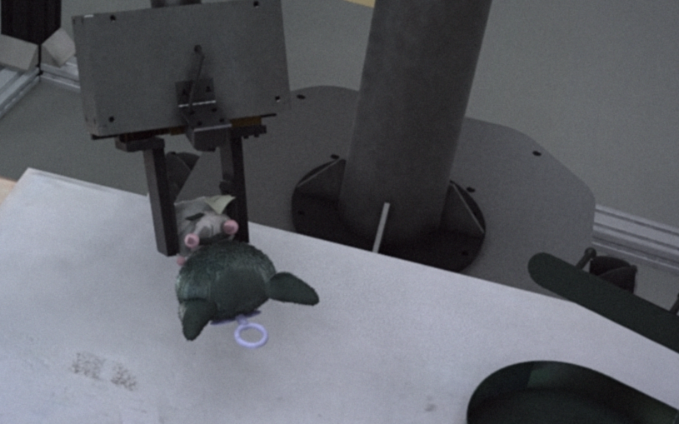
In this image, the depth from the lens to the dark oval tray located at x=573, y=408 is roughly 39.3 inches.
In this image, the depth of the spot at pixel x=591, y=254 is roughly 33.3 inches.
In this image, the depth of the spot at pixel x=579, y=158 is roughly 96.7 inches.
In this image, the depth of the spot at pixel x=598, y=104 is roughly 103.4 inches.
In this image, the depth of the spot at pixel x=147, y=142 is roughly 36.2 inches.
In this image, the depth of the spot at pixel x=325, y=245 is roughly 44.0 inches.
